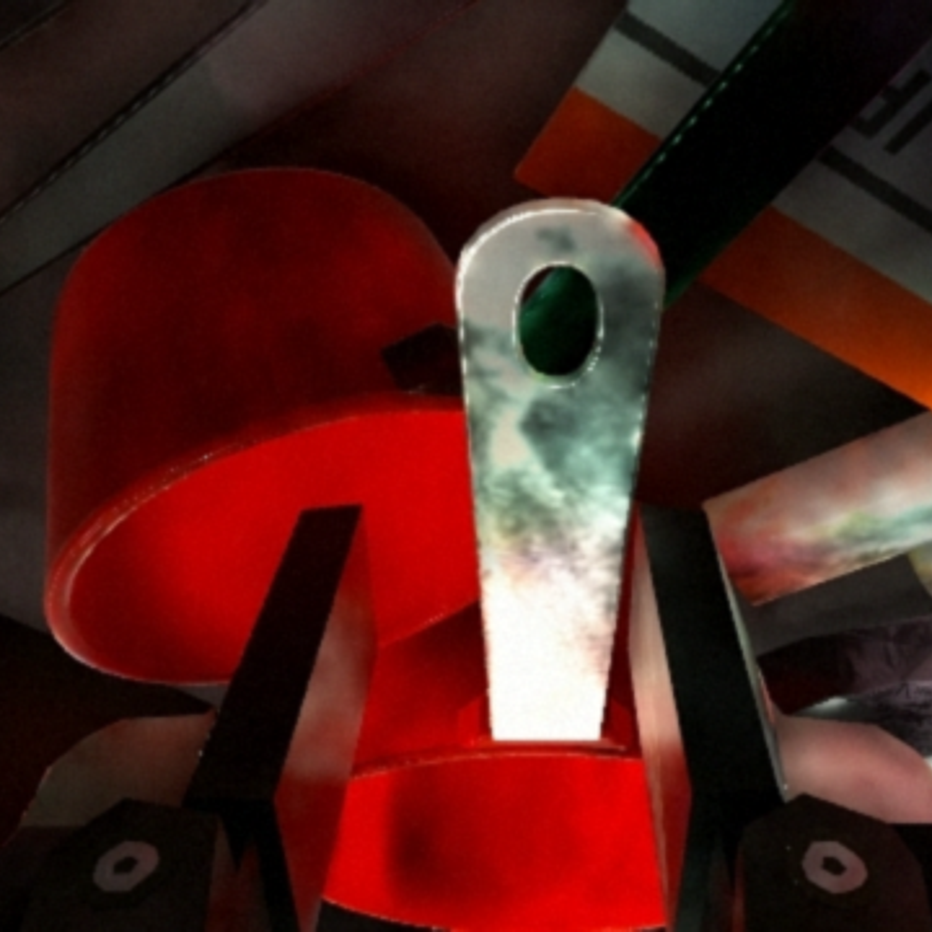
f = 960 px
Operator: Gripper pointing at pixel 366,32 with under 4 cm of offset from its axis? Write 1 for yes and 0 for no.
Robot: 0
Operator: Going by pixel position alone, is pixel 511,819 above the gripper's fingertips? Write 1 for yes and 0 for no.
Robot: 0
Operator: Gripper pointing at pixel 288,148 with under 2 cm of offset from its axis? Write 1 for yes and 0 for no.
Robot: 0
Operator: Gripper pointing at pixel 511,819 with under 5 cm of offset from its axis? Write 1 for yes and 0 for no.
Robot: 0
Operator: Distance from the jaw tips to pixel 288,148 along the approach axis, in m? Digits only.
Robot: 0.036
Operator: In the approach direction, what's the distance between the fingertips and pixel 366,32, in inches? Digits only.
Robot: 1.1
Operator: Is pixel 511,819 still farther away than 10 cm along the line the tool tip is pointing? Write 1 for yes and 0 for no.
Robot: 0
